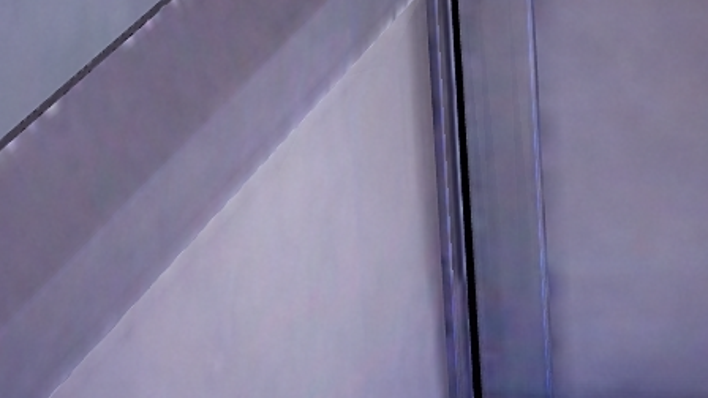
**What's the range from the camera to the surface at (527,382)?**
0.668 meters

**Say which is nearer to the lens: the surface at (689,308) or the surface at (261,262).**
the surface at (261,262)

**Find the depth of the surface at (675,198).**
0.648 meters

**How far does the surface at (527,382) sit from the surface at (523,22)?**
0.075 meters

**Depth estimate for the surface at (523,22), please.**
0.641 meters

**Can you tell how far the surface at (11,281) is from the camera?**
0.440 meters

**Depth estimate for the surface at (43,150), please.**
0.460 meters

